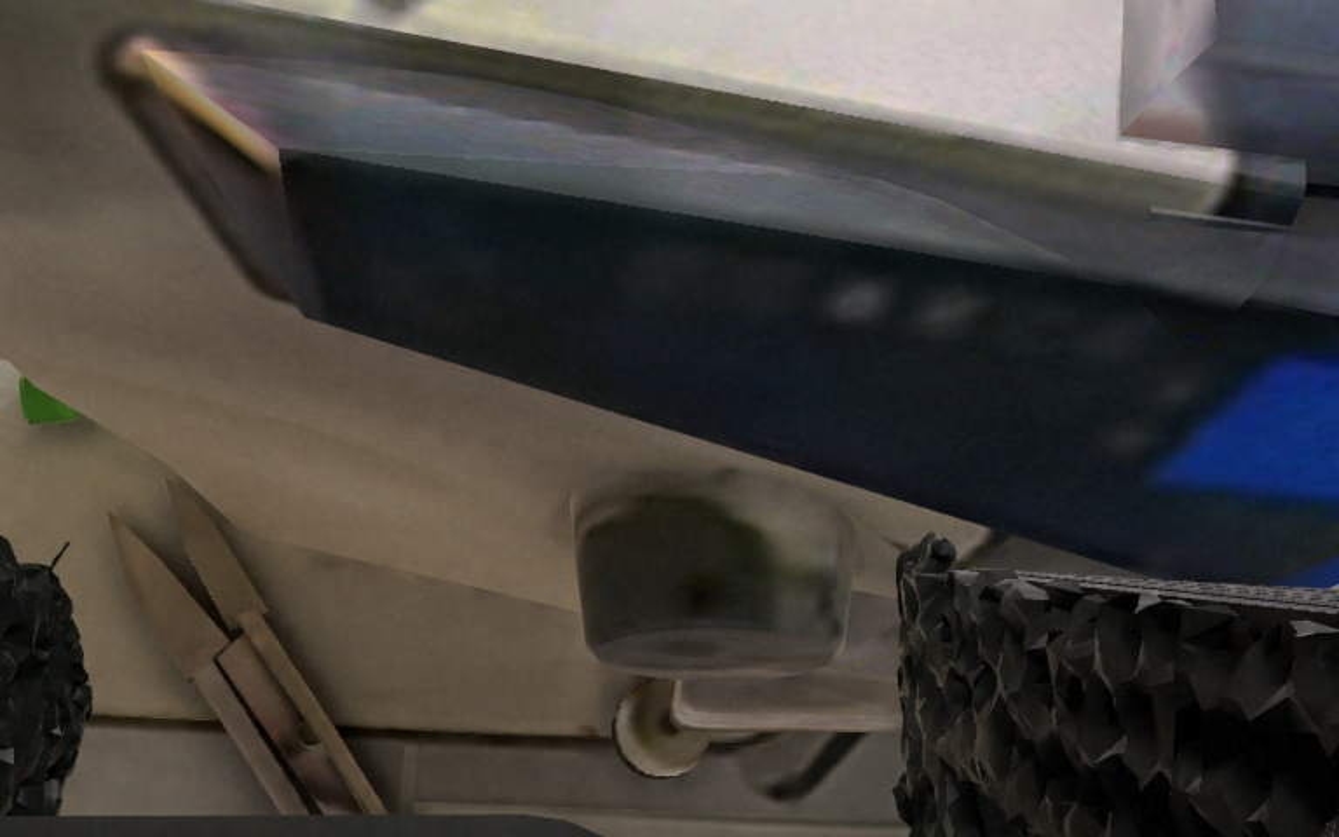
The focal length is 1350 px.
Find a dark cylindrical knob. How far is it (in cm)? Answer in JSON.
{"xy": [677, 546], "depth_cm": 23.3}
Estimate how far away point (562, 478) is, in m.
0.25
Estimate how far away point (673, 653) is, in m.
0.25
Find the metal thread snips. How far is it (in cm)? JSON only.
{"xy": [333, 769], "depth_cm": 31.9}
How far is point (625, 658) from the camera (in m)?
0.25
